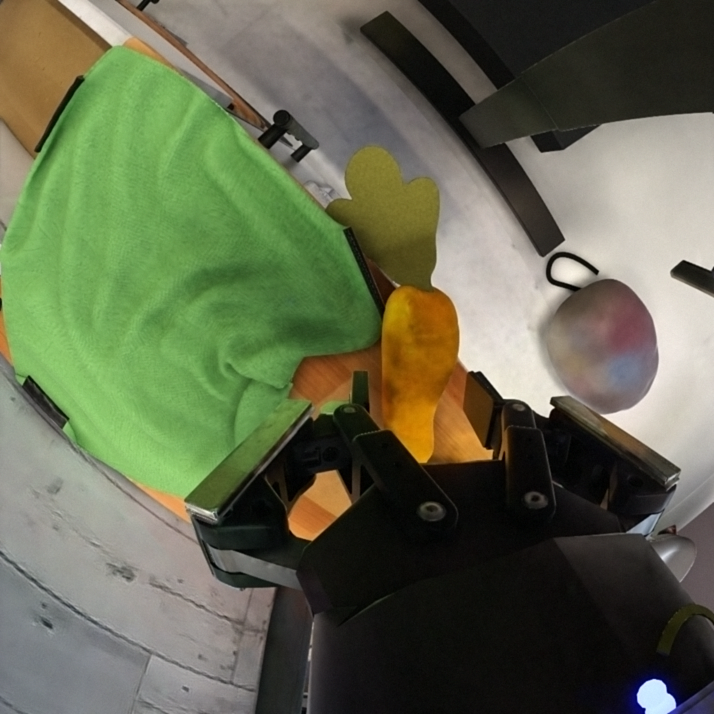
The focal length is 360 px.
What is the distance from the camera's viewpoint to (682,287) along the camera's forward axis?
28.57 inches

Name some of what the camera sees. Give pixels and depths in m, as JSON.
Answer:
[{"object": "orange yellow vegetable", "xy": [399, 242], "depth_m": 0.158}, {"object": "green cloth", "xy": [162, 358], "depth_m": 0.180}]

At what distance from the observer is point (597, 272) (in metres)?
0.715

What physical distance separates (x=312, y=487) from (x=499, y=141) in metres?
0.588

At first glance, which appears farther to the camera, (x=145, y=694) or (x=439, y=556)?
(x=145, y=694)

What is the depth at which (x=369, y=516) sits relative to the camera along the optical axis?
79mm

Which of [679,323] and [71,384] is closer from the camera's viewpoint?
[71,384]

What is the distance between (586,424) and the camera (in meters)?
0.104

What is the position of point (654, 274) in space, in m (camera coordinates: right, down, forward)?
(0.808, -0.224, 0.716)

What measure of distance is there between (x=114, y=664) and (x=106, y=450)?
0.516ft

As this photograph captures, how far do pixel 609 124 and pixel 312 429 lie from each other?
93.5 cm

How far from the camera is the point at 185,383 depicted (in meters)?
0.190

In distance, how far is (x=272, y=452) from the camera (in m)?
0.095

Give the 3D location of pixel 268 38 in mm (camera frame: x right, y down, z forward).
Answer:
(-179, -647, 506)

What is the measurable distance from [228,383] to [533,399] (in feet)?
2.933

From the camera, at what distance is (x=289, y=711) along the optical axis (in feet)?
0.510

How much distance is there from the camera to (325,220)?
0.147 metres

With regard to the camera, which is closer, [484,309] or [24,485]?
[24,485]
